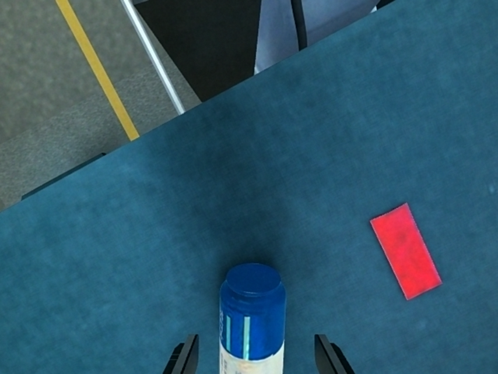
Is the red paper strip leftwards compared to the claw? no
How far should you strafe to line up with the spot at (x=184, y=12)? Give it in centimetres. A rough figure will do. 8 cm left
Do you know how far the fingertips are from the spot at (x=421, y=241)? Give it in centimetres. A rough figure will do. 22 cm
With 3 cm more along my pointing direction, would I still be short of the spot at (x=184, y=12)? yes
Tell me the sideways offset of the spot at (x=127, y=300) relative to the end effector. Give it in centimetres. A rough figure will do. 15 cm left
Estimate depth: the red paper strip. Give it in centimetres. A rough figure will do. 24 cm
Would the hand remain short of the spot at (x=127, y=300) following a 4 cm forward move along its axis? yes
